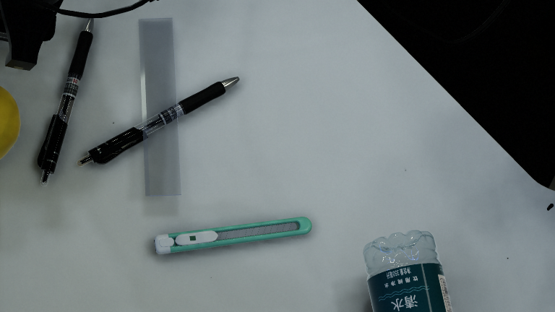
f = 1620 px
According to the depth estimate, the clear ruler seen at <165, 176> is 1.28 m from the camera.
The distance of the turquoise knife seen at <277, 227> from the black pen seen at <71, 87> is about 0.20 m.
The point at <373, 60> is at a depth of 1.34 m.
